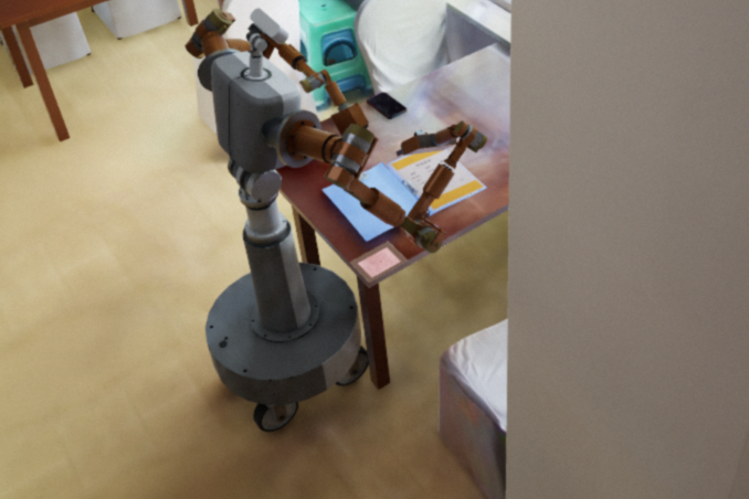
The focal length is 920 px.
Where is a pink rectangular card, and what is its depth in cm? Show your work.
Position in the image: (380, 256)
Edge pixels: (359, 272), (397, 250)
Apparent size = sqrt((397 - 359)**2 + (272 - 250)**2) = 44 px
Real size ~ 14.3 cm
Depth = focal length * real size / apparent size = 920 * 14.3 / 44 = 299.0 cm
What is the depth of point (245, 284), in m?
3.431
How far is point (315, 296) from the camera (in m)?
3.366
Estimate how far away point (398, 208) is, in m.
2.633
